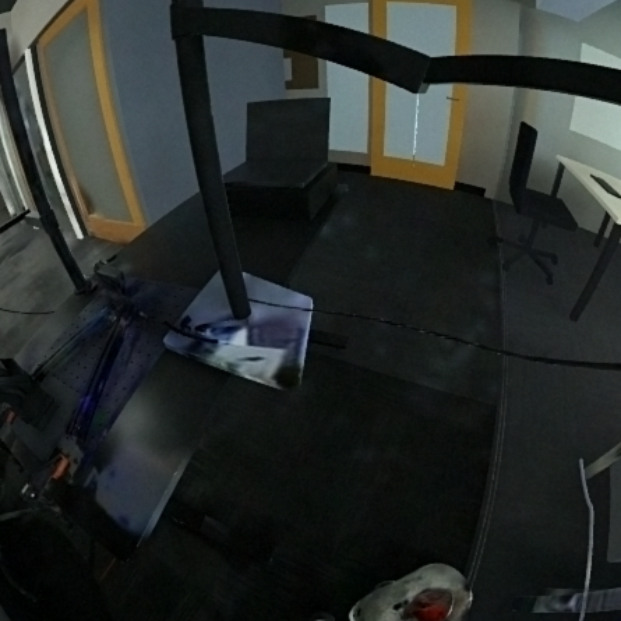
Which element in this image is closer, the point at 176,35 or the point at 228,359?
the point at 176,35

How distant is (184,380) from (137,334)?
0.537 ft

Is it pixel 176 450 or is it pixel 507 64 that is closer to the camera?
pixel 507 64

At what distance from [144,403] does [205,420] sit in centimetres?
11.7

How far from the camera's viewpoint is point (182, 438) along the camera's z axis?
15.59 inches

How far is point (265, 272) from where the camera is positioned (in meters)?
0.680

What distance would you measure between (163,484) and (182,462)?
0.042 metres

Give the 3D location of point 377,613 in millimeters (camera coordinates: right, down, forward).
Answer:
(171, 831, 557)

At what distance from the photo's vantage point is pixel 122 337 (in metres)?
0.529

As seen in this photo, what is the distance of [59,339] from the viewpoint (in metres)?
0.547

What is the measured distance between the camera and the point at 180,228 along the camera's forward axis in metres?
0.904

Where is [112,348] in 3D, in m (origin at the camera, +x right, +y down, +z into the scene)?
(-0.363, 0.067, 0.491)

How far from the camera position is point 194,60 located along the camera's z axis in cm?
26.5

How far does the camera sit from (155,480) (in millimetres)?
346

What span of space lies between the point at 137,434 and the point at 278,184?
2.328ft

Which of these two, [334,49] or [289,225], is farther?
[289,225]

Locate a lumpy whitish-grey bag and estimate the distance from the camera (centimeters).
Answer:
(434, 613), 51.6 centimeters

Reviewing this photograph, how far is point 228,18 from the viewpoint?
0.207 meters
